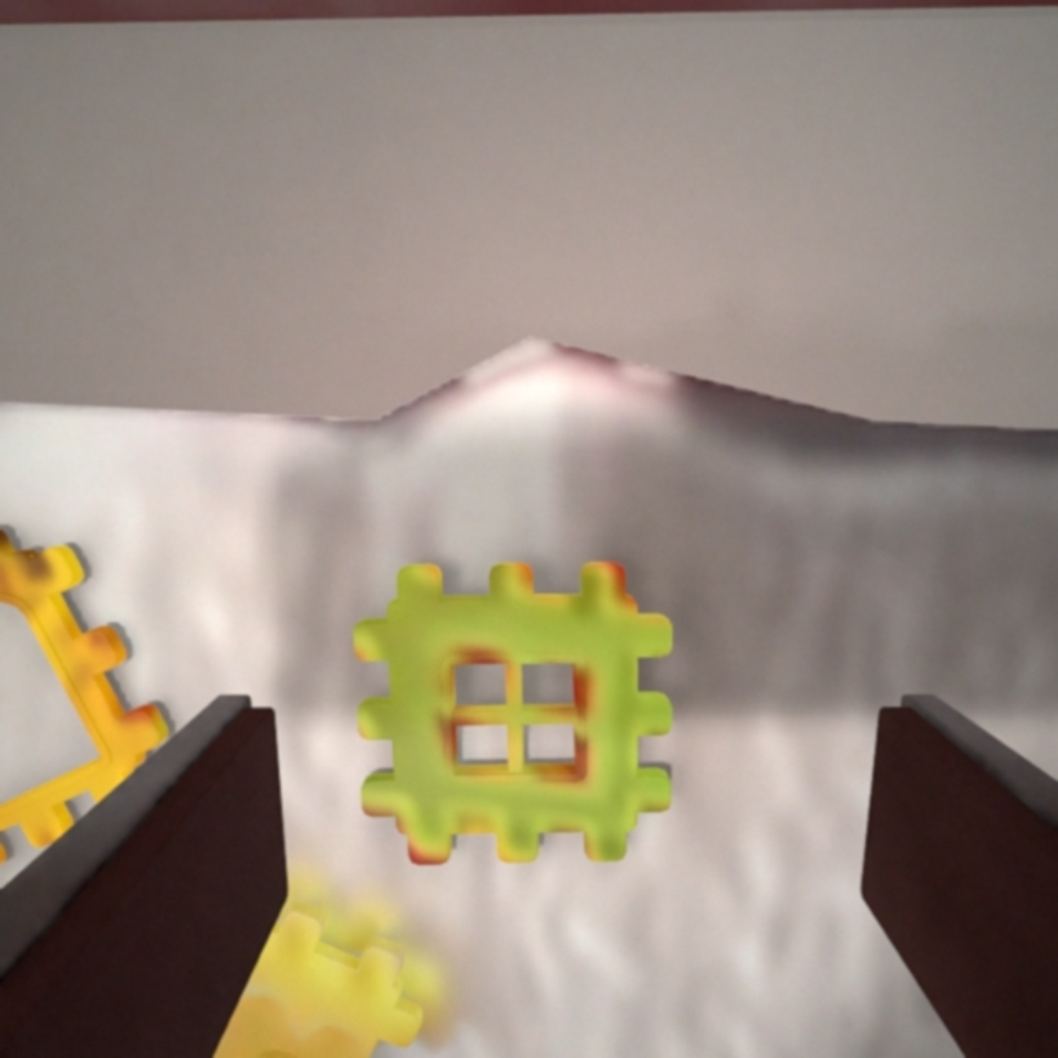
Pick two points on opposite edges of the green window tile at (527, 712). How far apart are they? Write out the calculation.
Physical span: about 5.4 cm
Endpoints: (356, 715), (672, 710)
Span in the image = sqrt((672 - 356)^2 + (715 - 710)^2) = 316 px
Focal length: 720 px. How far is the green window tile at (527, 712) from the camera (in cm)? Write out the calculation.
Distance from the camera = focal length * physical span / span in the image = 720 * 5.4 / 316 = 12.3 cm
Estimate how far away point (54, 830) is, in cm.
12.6
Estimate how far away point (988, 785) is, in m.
0.06
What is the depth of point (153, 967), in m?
0.05
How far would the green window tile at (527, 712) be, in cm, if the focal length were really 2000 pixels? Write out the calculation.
Distance from the camera = focal length * physical span / span in the image = 2000 * 5.4 / 316 = 34.2 cm
